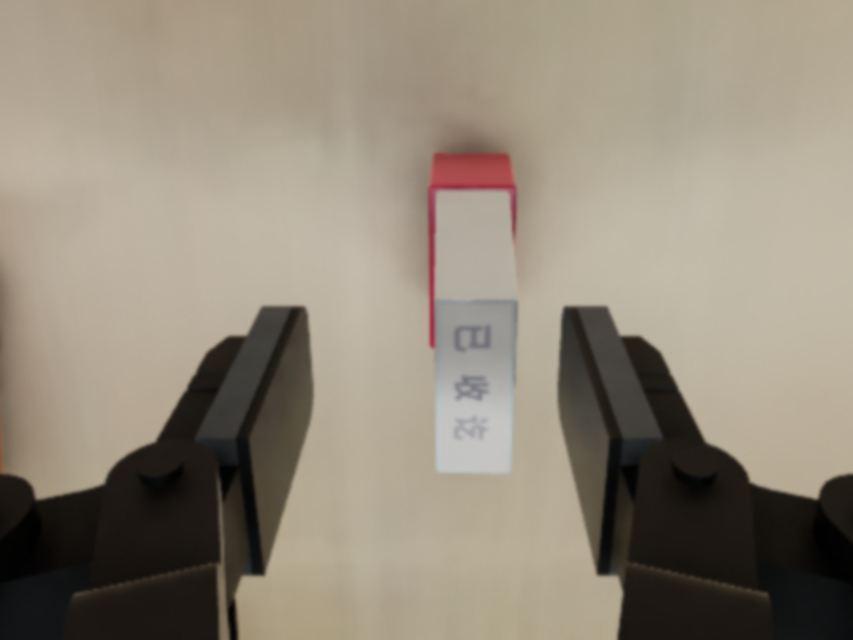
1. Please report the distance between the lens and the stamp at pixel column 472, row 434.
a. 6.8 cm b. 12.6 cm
b.
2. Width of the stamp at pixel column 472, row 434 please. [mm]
13 mm
